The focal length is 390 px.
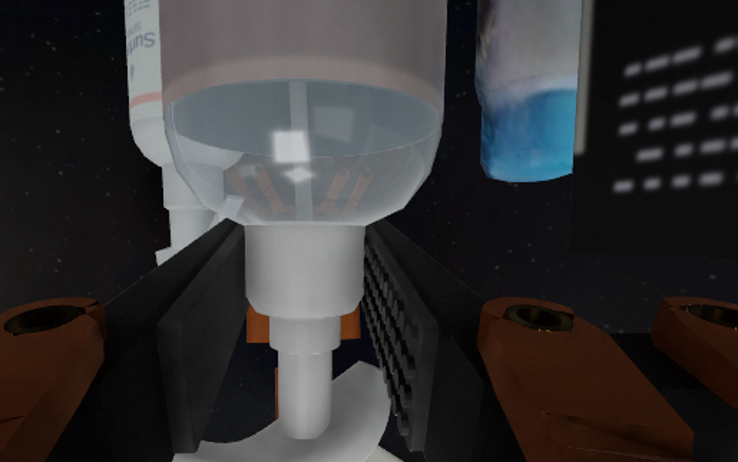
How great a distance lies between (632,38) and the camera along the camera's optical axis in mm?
112

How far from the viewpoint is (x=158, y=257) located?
23.1cm

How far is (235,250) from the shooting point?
79 mm

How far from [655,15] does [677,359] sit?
0.100 meters

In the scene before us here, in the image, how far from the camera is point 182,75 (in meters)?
0.071

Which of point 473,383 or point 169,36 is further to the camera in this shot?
point 169,36

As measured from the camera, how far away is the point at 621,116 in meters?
0.113

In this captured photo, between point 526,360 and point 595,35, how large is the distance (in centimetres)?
11.5

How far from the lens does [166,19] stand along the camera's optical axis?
75 millimetres

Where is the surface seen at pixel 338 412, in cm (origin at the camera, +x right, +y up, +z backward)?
(-0.9, -4.9, -9.7)

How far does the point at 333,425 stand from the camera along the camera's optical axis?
3.68 inches

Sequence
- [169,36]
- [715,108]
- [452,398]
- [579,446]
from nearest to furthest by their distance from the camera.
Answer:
1. [579,446]
2. [452,398]
3. [169,36]
4. [715,108]

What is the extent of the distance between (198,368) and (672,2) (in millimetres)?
131

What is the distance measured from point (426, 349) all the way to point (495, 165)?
0.420 ft

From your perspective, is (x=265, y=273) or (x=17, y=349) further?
(x=265, y=273)

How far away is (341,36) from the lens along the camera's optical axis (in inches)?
2.66

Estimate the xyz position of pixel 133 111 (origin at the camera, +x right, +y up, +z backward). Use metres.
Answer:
(-0.126, 0.061, -0.197)

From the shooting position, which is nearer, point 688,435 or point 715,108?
point 688,435

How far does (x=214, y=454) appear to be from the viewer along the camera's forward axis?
7.9 cm

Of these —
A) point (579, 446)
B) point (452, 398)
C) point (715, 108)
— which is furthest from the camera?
point (715, 108)

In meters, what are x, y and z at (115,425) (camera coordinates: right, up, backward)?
(-0.025, -0.019, -0.032)

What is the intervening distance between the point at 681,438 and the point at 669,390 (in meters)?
0.015

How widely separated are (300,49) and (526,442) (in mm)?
63
